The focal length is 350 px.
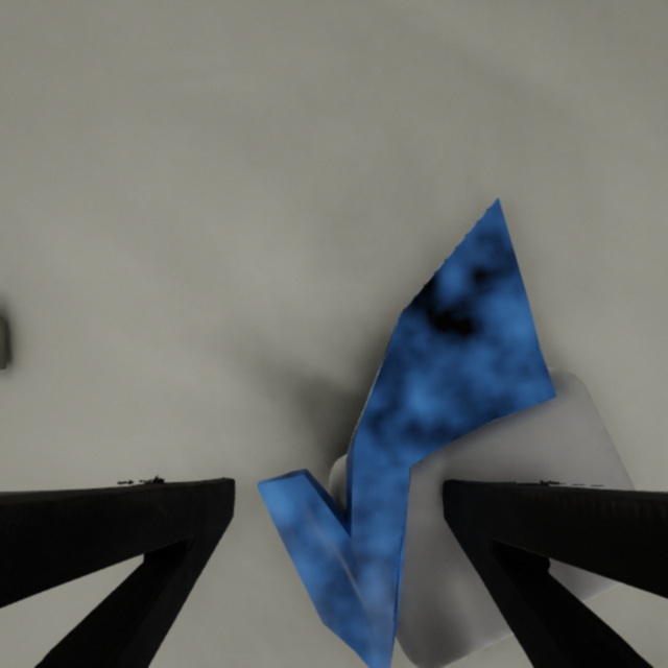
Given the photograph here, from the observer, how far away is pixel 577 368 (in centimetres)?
14.0

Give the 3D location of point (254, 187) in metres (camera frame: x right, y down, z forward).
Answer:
(-0.032, -0.060, 0.140)

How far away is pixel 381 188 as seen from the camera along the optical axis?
0.140 m

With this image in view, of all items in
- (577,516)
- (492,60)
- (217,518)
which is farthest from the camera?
(492,60)

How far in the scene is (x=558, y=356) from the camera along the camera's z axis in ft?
0.461

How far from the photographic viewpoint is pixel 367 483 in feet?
0.339

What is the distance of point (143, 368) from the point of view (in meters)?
0.142

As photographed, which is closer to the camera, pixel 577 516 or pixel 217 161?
pixel 577 516

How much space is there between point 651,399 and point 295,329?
148 millimetres

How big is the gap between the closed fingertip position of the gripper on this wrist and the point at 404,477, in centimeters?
2.0

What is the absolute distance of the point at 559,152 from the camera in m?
0.139

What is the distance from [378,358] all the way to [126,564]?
0.135 meters

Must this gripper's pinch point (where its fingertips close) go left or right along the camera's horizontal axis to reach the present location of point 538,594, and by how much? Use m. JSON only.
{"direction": "right", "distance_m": 0.039}

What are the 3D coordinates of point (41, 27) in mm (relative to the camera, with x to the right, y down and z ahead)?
(-119, -124, 140)

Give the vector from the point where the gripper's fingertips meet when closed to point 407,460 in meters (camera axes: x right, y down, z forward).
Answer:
(0.020, -0.010, 0.002)

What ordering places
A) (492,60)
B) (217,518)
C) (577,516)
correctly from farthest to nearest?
1. (492,60)
2. (217,518)
3. (577,516)

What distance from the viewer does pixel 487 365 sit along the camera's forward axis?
4.11 inches

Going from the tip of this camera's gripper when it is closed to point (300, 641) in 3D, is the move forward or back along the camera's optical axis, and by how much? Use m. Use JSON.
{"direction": "forward", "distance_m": 0.042}

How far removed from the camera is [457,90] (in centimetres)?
13.9

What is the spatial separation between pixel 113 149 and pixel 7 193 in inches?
1.84

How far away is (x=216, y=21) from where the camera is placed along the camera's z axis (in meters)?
0.139

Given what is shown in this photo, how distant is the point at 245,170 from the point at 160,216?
0.130 ft

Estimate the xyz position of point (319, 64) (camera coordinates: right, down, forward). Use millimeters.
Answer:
(-6, -109, 139)

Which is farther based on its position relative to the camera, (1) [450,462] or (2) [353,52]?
(2) [353,52]

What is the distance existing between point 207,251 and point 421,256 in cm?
8.7

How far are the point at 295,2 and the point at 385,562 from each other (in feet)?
0.680

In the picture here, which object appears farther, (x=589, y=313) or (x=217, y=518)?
(x=589, y=313)
